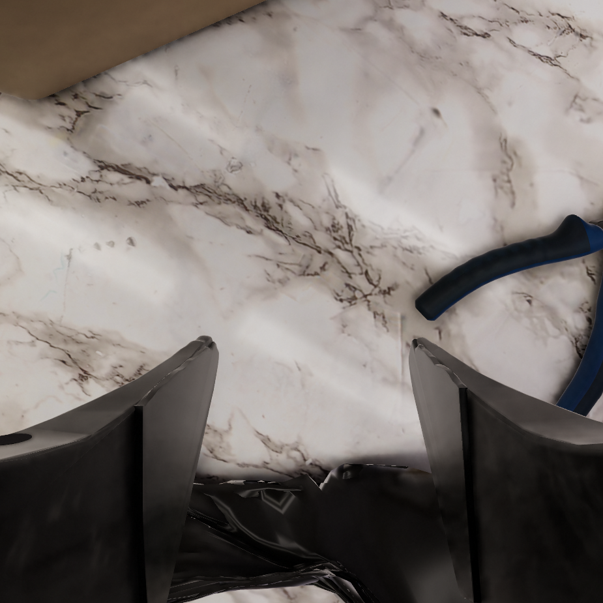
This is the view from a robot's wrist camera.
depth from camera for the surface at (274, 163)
about 236mm
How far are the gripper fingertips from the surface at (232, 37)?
about 179mm
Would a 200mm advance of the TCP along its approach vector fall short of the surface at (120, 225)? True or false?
false
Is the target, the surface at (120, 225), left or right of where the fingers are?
left
